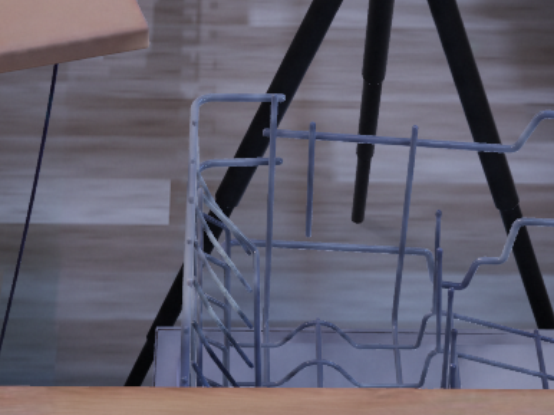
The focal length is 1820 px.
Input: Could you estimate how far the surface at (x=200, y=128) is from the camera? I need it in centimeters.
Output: ~219 centimeters
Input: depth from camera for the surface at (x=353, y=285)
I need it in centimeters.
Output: ~200 centimeters
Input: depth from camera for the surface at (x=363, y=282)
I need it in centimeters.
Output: ~200 centimeters
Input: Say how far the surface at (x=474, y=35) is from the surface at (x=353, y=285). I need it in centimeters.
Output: ~49 centimeters
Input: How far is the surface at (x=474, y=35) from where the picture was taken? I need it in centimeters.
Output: ~234 centimeters
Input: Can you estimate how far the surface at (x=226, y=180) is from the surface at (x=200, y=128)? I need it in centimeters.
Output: ~61 centimeters
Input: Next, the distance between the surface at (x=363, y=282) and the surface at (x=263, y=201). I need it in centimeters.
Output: ~17 centimeters
